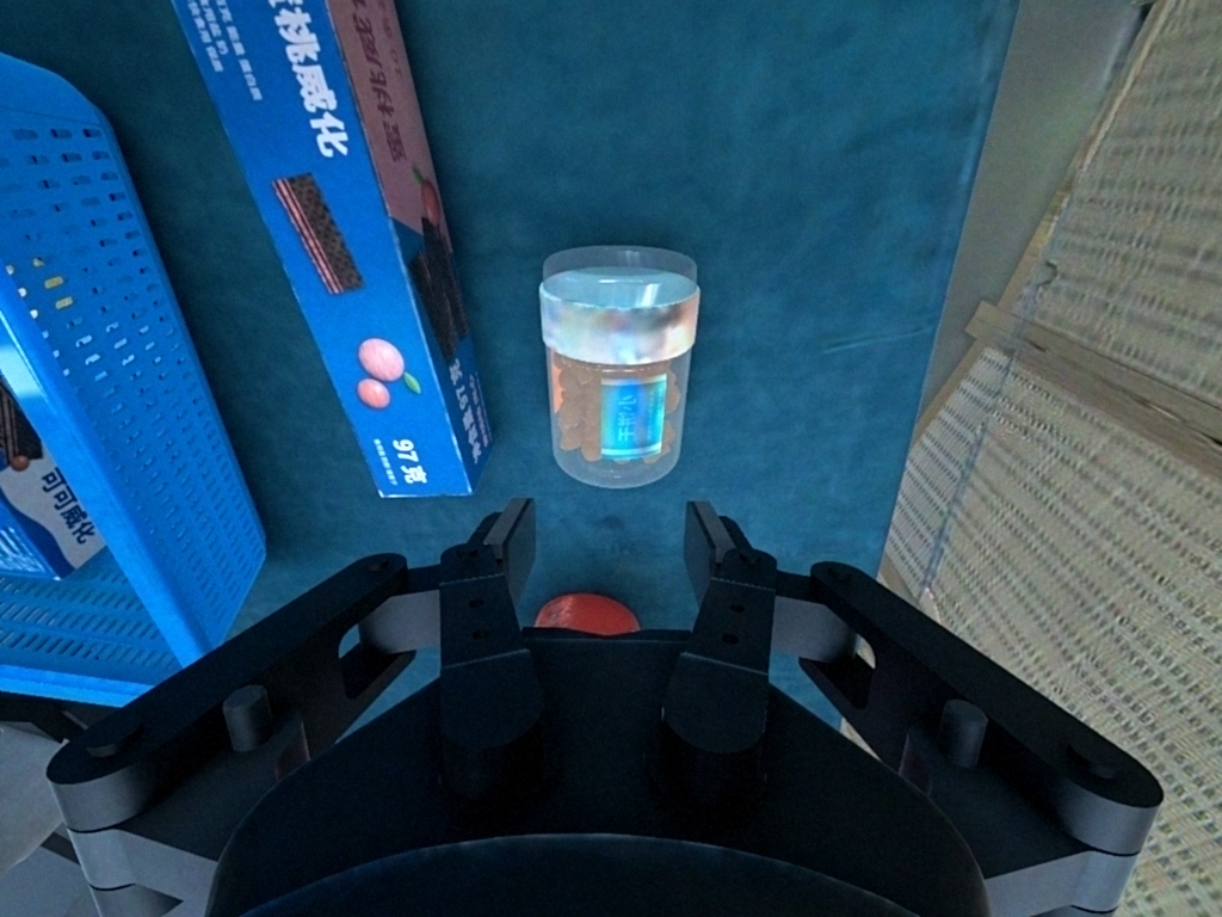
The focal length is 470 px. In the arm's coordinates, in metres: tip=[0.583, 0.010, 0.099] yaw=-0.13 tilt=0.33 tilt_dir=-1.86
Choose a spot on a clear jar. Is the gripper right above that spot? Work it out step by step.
Clear jar: pixel (613, 429)
Where the gripper would land: (619, 434)
Gap right in the image ≈ -0.003 m
Gap up in the image ≈ 0.002 m
Image right, in the arm's axes = (cos(yaw), sin(yaw)) = (cos(-0.13), sin(-0.13)) = (0.992, -0.130)
Image up, in the arm's axes = (-sin(yaw), cos(yaw)) = (0.130, 0.992)
Move = gap right · image right + gap up · image up = -0.003 · (0.992, -0.130) + 0.002 · (0.130, 0.992) = (-0.003, 0.002) m
New position = tip + move = (0.583, 0.010) + (-0.003, 0.002) = (0.580, 0.012) m
Distance to move = √((-0.003)² + 0.002²) = 0.004 m
Lined up (within 0.02 m)? 0.004 < 0.02, so yes
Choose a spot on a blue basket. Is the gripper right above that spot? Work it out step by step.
Blue basket: pixel (181, 559)
Where the gripper would land: (619, 434)
Gap right in the image ≈ -0.235 m
Gap up in the image ≈ -0.085 m
Image right, in the arm's axes = (cos(yaw), sin(yaw)) = (cos(-0.13), sin(-0.13)) = (0.992, -0.130)
Image up, in the arm's axes = (-sin(yaw), cos(yaw)) = (0.130, 0.992)
Move = gap right · image right + gap up · image up = -0.235 · (0.992, -0.130) + (-0.085) · (0.130, 0.992) = (-0.244, -0.054) m
New position = tip + move = (0.583, 0.010) + (-0.244, -0.054) = (0.339, -0.044) m
Distance to move = √((-0.244)² + (-0.054)²) = 0.250 m
Lined up (within 0.02 m)? 0.250 ≥ 0.02, so no
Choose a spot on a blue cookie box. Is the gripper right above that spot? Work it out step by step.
Blue cookie box: pixel (356, 238)
Where the gripper would land: (619, 434)
Gap right in the image ≈ -0.103 m
Gap up in the image ≈ 0.072 m
Image right, in the arm's axes = (cos(yaw), sin(yaw)) = (cos(-0.13), sin(-0.13)) = (0.992, -0.130)
Image up, in the arm's axes = (-sin(yaw), cos(yaw)) = (0.130, 0.992)
Move = gap right · image right + gap up · image up = -0.103 · (0.992, -0.130) + 0.072 · (0.130, 0.992) = (-0.093, 0.085) m
New position = tip + move = (0.583, 0.010) + (-0.093, 0.085) = (0.490, 0.095) m
Distance to move = √((-0.093)² + 0.085²) = 0.126 m
Lined up (within 0.02 m)? 0.126 ≥ 0.02, so no
